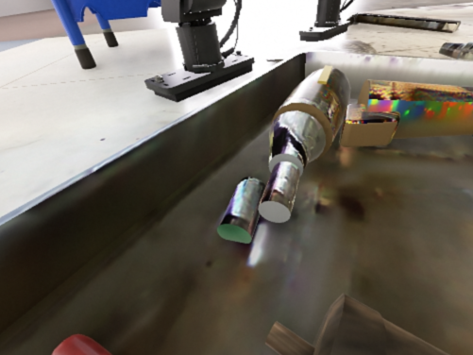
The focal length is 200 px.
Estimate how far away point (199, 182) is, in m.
0.175
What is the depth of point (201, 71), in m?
0.330
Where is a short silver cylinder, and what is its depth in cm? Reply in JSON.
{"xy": [238, 230], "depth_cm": 12.5}
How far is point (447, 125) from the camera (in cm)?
15.1
